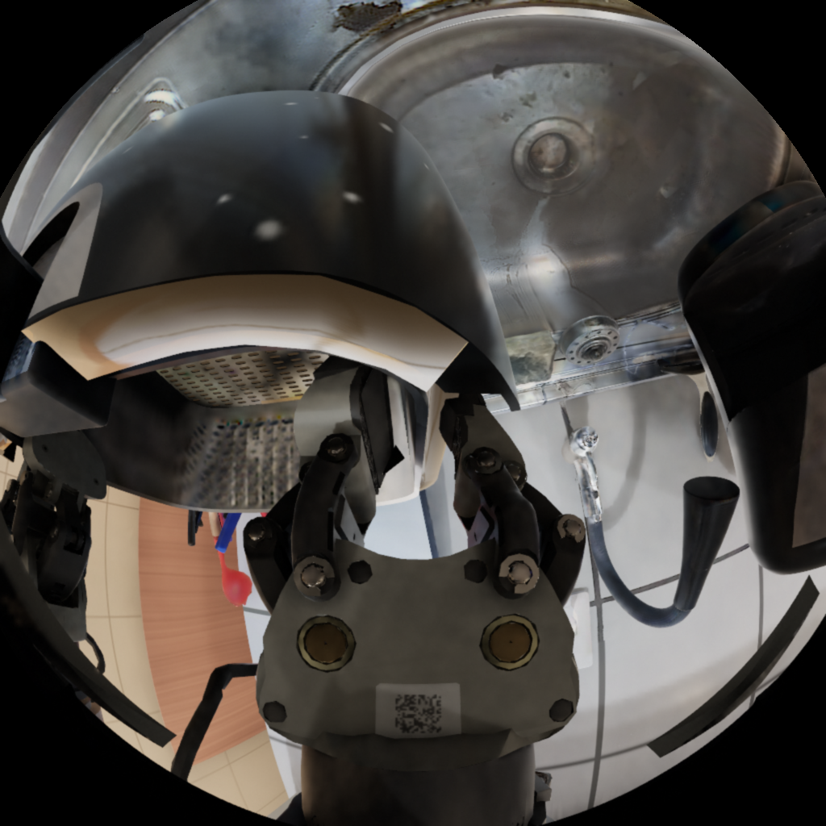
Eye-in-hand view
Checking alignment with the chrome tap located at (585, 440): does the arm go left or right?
Going by the photo, right.
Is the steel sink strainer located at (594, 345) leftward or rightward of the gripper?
That's right.
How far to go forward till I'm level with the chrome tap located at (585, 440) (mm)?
91 mm in the pointing direction.
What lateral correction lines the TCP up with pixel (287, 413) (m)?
Probably 0.118 m to the left.
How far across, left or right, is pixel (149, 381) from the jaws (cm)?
Probably 21.7 cm to the left.
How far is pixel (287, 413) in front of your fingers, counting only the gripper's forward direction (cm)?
About 8.2 cm.
